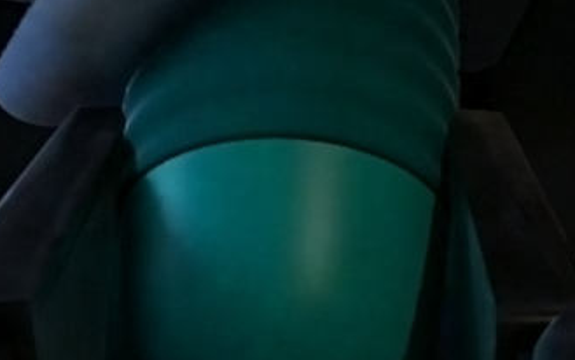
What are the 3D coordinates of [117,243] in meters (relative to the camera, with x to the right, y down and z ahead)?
(-0.015, 0.006, 0.087)

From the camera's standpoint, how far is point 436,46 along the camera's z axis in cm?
8.9

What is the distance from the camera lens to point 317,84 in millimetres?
79

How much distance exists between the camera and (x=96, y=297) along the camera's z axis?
80 mm

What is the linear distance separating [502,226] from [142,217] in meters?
0.029

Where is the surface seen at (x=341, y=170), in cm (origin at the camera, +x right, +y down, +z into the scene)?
(0.4, -0.1, 7.6)

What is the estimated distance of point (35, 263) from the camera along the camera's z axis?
67mm

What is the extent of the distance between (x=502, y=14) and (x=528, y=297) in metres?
0.194

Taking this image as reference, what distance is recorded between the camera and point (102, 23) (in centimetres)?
8.3

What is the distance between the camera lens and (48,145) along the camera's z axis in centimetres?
8.5

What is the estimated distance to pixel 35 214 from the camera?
7.3 cm

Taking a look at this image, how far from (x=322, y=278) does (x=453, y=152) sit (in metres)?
0.019

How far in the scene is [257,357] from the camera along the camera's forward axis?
7.1 centimetres

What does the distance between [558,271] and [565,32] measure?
21.1 centimetres
